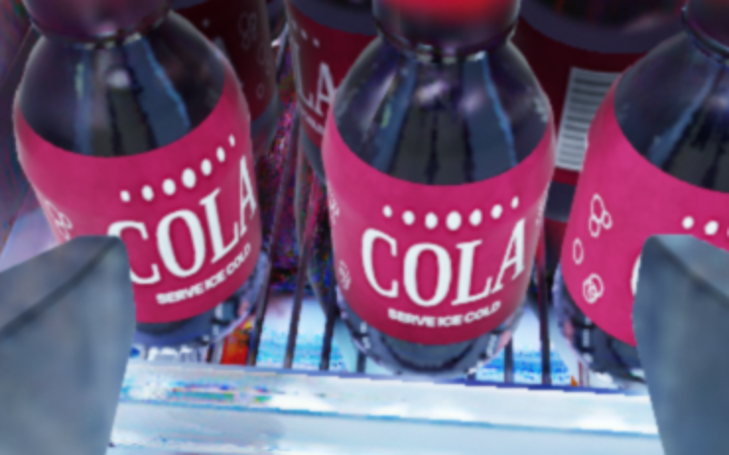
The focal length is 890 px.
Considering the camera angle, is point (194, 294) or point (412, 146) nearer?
point (412, 146)

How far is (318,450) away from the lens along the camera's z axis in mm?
235

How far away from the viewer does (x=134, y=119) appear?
176mm

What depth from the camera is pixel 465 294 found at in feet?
0.654

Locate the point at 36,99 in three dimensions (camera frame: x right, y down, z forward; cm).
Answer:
(-6.5, -2.6, 18.0)

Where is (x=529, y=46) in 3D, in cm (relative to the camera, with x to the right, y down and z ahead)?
(4.1, -4.5, 22.3)

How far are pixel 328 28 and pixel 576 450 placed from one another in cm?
12.3

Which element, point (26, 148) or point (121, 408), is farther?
point (121, 408)

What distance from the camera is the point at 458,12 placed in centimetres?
15.3

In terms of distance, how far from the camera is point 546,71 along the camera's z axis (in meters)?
0.224

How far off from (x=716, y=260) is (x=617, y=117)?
4.42 inches

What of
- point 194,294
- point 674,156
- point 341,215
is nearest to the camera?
point 674,156

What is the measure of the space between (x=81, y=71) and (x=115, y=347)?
0.104m

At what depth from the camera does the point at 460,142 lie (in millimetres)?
171

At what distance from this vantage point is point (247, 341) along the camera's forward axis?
15.68 inches

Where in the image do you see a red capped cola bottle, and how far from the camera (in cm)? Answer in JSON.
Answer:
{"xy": [446, 284], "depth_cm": 19.5}

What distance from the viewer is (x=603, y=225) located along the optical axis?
0.633 ft

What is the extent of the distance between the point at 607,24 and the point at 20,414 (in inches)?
6.92
